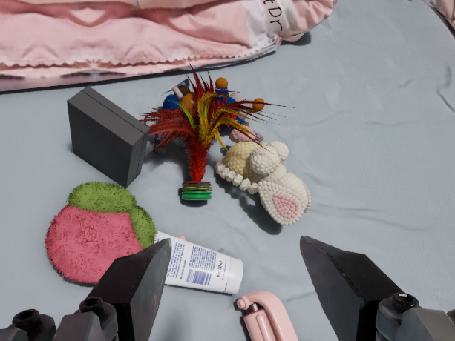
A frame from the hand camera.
Query: Give the lateral move that would center the gripper on the dark grey small box seen at <120, 141>.
Result: Best guess: 9.8 cm to the left.
Query: Where do I need to move, side to side and up and down, to be pointing at the pink cylindrical gadget seen at <281, 338>?
Result: Approximately 5.0 cm to the right and 14.3 cm down.
Query: Guess how far the dark grey small box seen at <120, 141> is from the lens.
Result: Its depth is about 27.4 cm.
